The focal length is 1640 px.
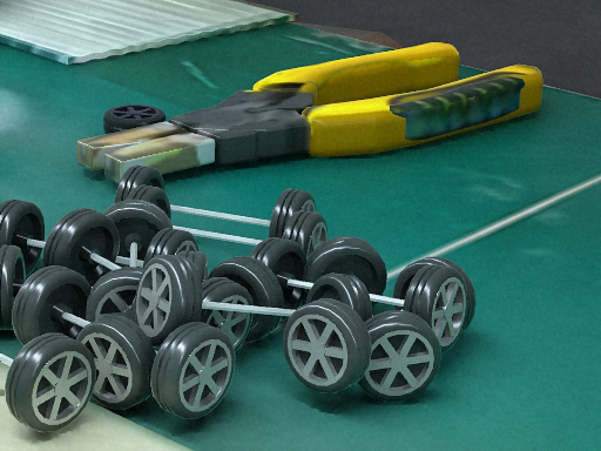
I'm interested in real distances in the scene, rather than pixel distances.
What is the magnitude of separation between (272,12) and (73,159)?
0.195 meters

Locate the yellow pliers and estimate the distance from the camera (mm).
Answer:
[310,96], 550 mm

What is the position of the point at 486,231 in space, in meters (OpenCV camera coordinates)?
(0.054, 0.002, 0.474)

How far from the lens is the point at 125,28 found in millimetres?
662

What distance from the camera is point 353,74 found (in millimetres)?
576

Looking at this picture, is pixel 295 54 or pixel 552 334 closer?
pixel 552 334

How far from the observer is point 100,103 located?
578mm

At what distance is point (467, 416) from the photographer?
0.368m

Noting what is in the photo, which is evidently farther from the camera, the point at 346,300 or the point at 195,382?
the point at 346,300

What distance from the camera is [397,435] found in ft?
1.176

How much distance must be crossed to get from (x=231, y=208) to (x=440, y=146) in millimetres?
93

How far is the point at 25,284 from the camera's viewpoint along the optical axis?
0.376 meters

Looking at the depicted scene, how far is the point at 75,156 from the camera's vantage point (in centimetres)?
52.4

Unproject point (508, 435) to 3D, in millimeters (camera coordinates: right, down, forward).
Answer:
(46, 46, 360)

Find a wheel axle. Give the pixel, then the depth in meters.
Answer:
[186, 361], 0.346 meters

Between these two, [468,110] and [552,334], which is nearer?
[552,334]

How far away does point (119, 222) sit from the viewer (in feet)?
1.382

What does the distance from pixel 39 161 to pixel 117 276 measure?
0.152 m

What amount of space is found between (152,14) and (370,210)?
0.759 feet
